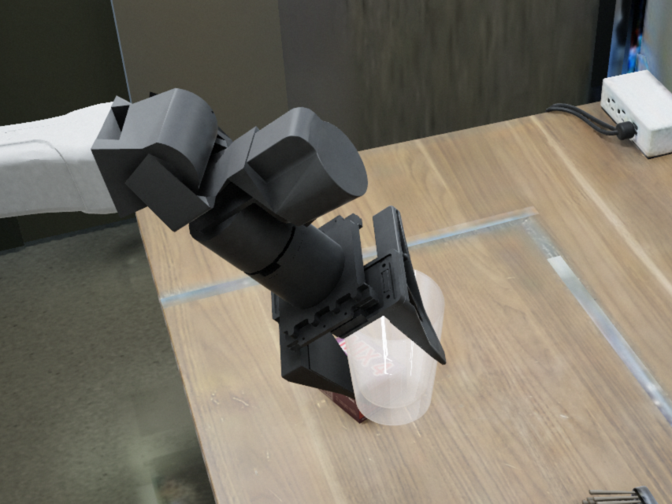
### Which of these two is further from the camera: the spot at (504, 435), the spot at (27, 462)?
spot at (27, 462)

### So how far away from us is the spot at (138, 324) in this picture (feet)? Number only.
8.8

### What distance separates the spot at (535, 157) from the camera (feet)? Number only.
5.2

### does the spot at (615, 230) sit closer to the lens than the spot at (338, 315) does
No.

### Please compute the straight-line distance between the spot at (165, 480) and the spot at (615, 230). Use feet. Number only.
3.9

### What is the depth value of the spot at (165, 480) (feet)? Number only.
7.6

